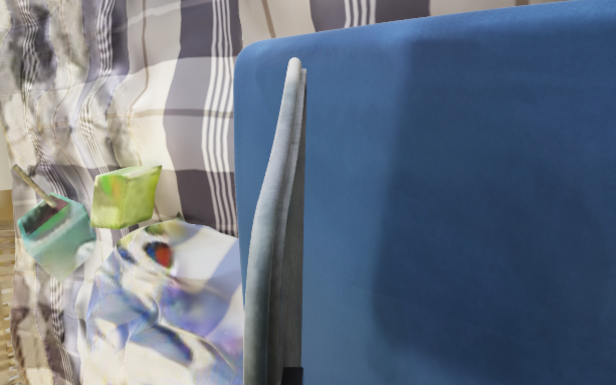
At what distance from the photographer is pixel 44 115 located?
4.058 ft

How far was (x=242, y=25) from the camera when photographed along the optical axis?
815 mm

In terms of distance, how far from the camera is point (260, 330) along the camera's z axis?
17.1 centimetres

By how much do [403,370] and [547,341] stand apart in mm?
115

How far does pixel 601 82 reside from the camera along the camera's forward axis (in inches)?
12.32

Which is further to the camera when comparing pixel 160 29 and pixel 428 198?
pixel 160 29

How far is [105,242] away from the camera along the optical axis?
1.23 metres

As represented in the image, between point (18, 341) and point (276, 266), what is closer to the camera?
point (276, 266)

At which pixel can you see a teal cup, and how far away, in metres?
(69, 237), 1.237 metres

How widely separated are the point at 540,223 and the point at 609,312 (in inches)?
2.12

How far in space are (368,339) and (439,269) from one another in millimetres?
90

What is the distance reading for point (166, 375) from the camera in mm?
1000

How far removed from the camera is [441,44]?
38.2 cm

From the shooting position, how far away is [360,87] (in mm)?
437

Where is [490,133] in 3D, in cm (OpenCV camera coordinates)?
(9.8, -3.2, 36.3)

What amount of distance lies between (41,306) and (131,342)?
1.507 feet

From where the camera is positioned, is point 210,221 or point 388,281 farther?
point 210,221

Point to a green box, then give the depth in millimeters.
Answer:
(112,197), 958 millimeters

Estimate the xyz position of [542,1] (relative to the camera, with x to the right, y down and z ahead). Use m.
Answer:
(0.189, -0.154, 0.552)
